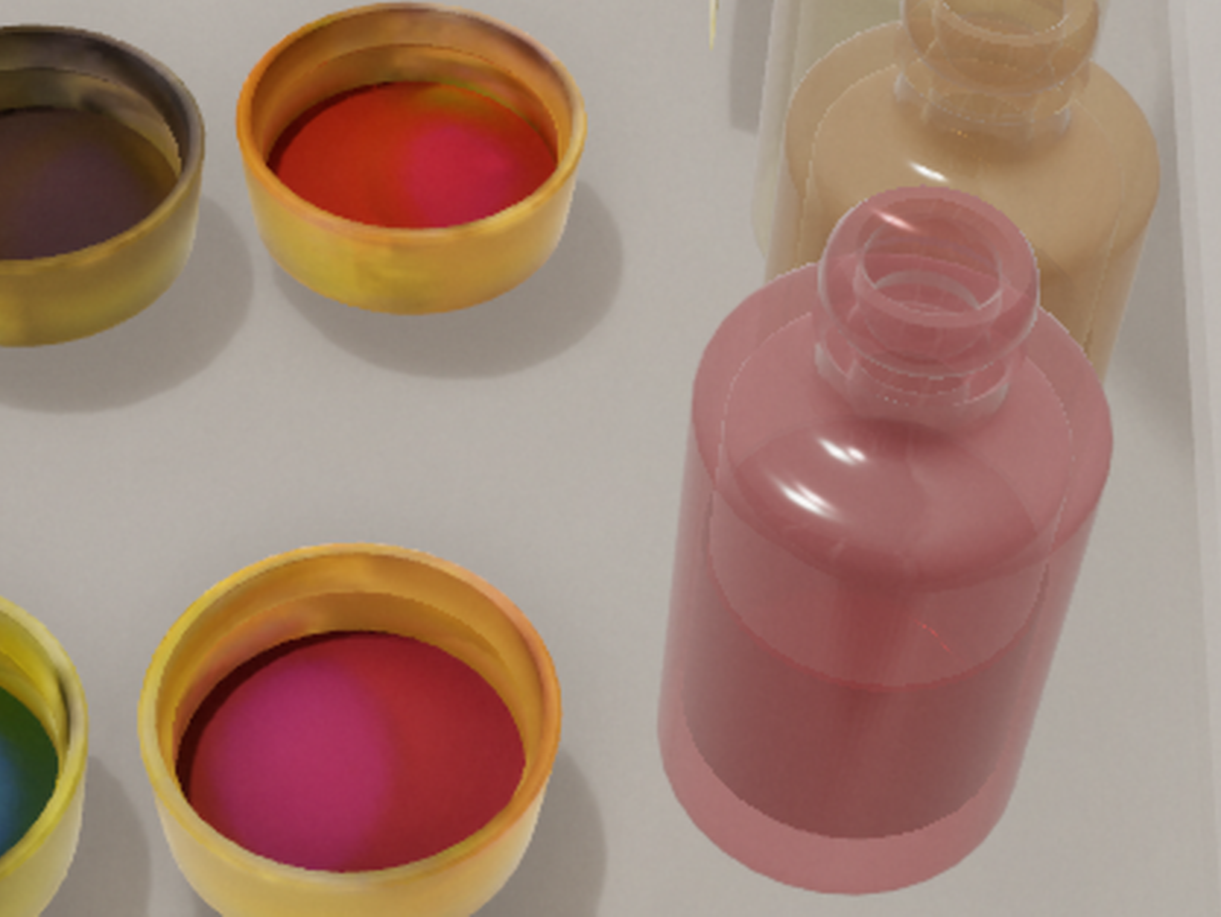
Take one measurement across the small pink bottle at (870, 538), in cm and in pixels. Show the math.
True size ≈ 2.5 cm
Opposite edges: (677, 517), (1083, 562)
Size in the image = √((1083 − 677)² + (562 − 517)²) = 408 px
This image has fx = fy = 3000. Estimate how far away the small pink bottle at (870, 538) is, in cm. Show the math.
Distance from the camera = focal length × true size ÷ size in the image = 3000 × 2.5 ÷ 408 = 18.4 cm
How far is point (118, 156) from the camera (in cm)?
23.4
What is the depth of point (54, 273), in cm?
21.6
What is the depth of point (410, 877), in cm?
18.3
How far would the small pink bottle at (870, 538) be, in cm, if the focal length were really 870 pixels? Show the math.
Distance from the camera = focal length × true size ÷ size in the image = 870 × 2.5 ÷ 408 = 5.3 cm
